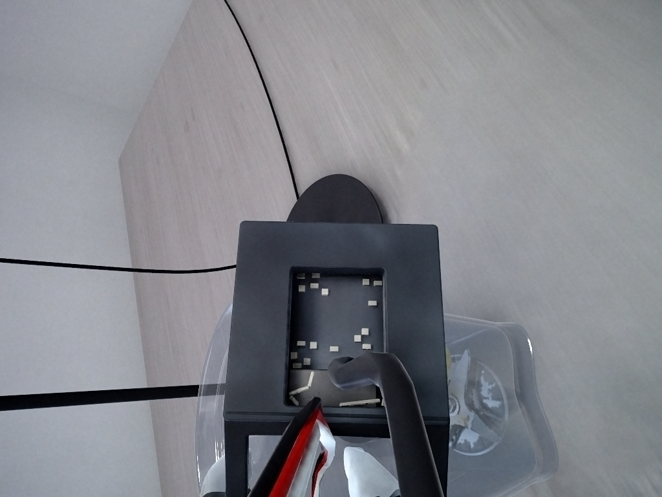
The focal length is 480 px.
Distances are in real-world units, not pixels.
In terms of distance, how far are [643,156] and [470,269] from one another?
0.149 meters

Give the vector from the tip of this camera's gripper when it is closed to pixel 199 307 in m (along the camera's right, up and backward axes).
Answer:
(-0.207, -0.013, -0.591)

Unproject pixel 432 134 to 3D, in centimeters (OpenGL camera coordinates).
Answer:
(9.7, 10.8, -46.1)

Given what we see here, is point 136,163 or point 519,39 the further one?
point 136,163

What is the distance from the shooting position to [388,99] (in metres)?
0.513

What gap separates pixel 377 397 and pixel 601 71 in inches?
13.47

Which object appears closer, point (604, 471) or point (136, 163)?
point (604, 471)

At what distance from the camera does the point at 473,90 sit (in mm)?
432

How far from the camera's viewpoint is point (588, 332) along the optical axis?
0.333m

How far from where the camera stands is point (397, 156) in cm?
49.2

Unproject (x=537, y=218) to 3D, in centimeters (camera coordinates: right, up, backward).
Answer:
(15.8, 2.3, -37.2)

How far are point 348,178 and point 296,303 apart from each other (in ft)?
1.332

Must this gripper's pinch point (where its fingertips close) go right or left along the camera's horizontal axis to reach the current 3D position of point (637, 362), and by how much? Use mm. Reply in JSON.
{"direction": "right", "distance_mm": 201}

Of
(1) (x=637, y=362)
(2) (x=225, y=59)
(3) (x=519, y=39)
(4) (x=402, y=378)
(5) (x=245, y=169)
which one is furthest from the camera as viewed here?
(2) (x=225, y=59)

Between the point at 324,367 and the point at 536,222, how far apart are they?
307 mm

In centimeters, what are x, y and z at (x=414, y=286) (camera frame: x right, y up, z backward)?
(1.9, -0.9, -11.1)

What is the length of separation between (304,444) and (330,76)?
0.588 metres

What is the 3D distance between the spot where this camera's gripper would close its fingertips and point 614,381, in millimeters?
229

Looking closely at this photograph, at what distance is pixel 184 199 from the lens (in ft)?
2.896

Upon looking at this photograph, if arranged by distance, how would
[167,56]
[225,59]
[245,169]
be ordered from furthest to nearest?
1. [167,56]
2. [225,59]
3. [245,169]

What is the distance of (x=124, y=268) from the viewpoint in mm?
444

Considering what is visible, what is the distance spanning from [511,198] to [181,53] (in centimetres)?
83.1

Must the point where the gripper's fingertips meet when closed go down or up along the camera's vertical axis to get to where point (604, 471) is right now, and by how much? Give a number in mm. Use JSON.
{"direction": "down", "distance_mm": 64}

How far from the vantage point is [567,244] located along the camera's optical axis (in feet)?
1.154

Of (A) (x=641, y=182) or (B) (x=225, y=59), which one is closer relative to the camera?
(A) (x=641, y=182)

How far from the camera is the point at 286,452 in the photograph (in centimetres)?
5.2

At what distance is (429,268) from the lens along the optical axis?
113 mm
